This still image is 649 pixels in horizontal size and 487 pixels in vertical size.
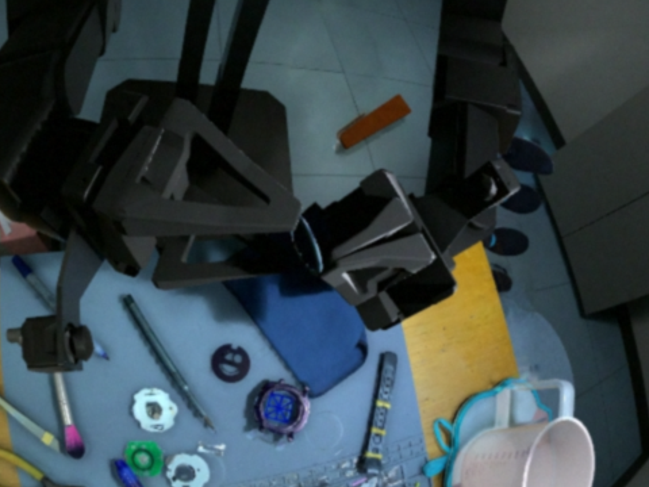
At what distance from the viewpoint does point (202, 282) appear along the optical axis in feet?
0.753

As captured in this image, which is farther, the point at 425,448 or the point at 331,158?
the point at 331,158

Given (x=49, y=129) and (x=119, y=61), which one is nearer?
(x=49, y=129)

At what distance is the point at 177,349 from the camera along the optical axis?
0.354 metres

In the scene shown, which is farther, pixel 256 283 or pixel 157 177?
pixel 256 283

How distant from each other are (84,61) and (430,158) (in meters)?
0.362

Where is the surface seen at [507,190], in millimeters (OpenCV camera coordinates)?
(117, -35, 238)

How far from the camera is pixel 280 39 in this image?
178.7 cm

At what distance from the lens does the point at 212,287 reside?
39.0cm

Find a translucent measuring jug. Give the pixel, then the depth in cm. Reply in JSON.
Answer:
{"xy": [537, 472], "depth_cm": 39.6}

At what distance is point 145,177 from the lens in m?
0.159

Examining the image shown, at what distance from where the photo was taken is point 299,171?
1535 millimetres

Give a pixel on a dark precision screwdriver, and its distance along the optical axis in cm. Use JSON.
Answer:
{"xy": [166, 360], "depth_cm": 33.7}

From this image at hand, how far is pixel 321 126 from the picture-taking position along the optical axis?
166.2 cm

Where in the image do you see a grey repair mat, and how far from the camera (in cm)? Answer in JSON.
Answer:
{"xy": [210, 321], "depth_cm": 37.6}

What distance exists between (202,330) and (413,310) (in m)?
0.204

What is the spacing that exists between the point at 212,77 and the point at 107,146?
1579 millimetres

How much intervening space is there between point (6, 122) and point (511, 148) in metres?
1.032

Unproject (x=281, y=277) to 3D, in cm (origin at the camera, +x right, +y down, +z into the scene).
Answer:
(-4.4, 3.6, 41.7)

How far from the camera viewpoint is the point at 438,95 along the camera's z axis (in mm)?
427
